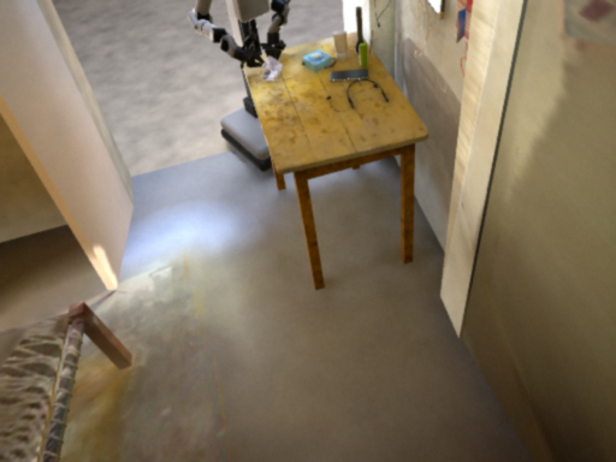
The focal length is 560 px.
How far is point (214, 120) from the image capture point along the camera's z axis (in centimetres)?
366.4

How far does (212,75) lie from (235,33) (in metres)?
1.161

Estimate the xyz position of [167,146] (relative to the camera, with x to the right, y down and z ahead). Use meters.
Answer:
(-0.888, -0.538, 3.528)

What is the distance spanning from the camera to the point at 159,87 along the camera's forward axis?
13.327 feet

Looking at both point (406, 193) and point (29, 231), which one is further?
point (29, 231)

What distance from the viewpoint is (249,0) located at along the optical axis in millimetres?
2703

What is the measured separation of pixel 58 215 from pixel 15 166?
0.372 m

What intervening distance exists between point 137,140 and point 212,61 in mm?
1002

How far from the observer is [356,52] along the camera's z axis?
8.260 ft

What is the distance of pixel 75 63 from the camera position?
270.9 centimetres

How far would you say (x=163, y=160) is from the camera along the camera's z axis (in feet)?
11.242

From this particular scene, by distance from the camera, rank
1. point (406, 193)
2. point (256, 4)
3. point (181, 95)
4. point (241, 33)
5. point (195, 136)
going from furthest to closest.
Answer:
point (181, 95), point (195, 136), point (241, 33), point (256, 4), point (406, 193)

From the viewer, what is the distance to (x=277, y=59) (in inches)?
98.64

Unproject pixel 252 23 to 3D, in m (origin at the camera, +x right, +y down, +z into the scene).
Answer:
(-0.294, -1.091, 2.926)

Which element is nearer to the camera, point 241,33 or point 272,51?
point 272,51

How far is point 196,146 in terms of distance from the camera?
11.449ft

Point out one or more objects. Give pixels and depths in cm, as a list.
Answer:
- black phone (336, 77): 238.6 cm

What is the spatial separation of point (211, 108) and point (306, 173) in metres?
1.907
